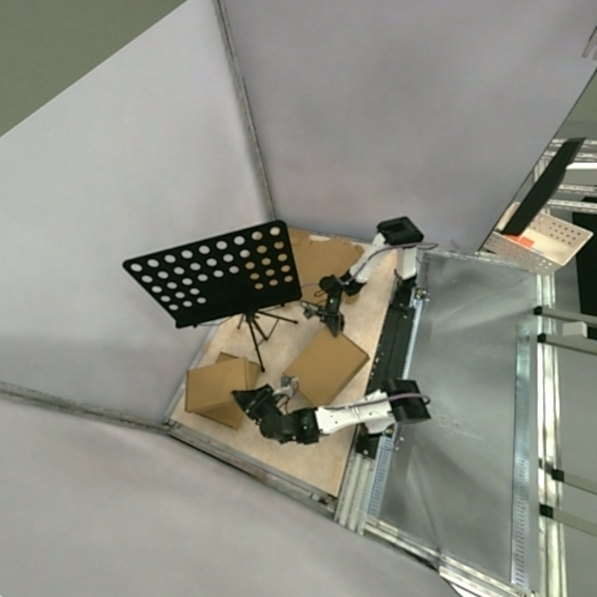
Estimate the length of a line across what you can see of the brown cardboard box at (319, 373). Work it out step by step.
Real size ≈ 26.9 cm
Edges: (300, 395), (350, 338)
Apparent size = √((350 - 300)² + (395 - 338)²) = 76 px
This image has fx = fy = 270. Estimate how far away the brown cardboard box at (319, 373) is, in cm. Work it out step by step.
Distance = focal length × real size / apparent size = 270 × 26.9 / 76 = 95.6 cm
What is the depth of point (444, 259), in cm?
129.0
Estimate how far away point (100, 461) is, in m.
0.481
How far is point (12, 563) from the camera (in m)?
0.204
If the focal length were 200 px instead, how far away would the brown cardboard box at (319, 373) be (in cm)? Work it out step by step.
Distance = focal length × real size / apparent size = 200 × 26.9 / 76 = 70.8 cm
